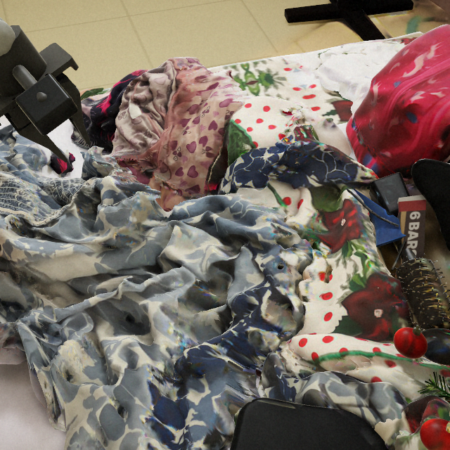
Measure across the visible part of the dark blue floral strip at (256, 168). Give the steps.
Physical size ≈ 5.3 cm
Endpoints: (245, 152), (267, 184)
Size in pixels = √((267 - 245)² + (184 - 152)²) = 39 px
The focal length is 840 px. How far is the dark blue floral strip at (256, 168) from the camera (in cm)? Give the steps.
Distance = focal length × physical size / size in pixels = 840 × 5.3 / 39 = 114.2 cm
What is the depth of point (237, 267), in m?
0.990
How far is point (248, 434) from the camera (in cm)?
82.8
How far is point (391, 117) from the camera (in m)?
1.076
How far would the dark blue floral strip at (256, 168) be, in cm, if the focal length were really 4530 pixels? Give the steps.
Distance = focal length × physical size / size in pixels = 4530 × 5.3 / 39 = 615.6 cm
